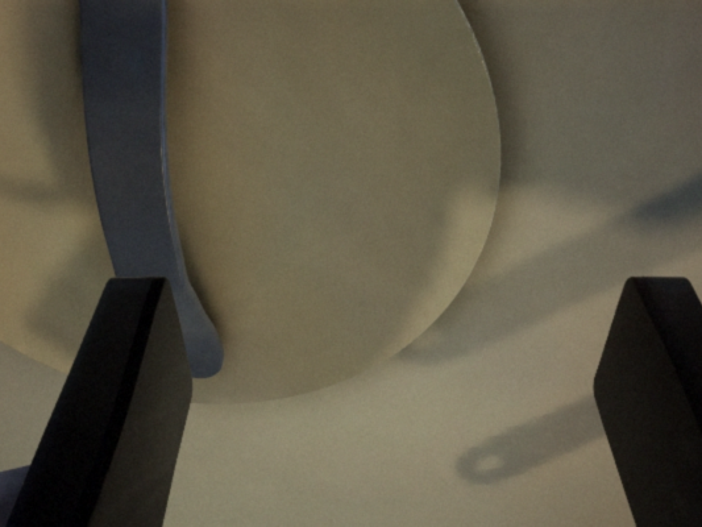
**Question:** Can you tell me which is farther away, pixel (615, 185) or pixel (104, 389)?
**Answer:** pixel (615, 185)

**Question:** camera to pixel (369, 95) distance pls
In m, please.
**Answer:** 0.203m

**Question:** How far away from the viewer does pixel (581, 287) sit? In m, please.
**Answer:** 0.255m

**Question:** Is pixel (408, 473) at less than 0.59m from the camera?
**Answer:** yes

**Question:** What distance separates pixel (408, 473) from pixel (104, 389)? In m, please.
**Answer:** 0.276m

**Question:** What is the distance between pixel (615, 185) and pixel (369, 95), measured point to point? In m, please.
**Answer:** 0.085m

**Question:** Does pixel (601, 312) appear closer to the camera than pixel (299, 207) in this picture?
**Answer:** no

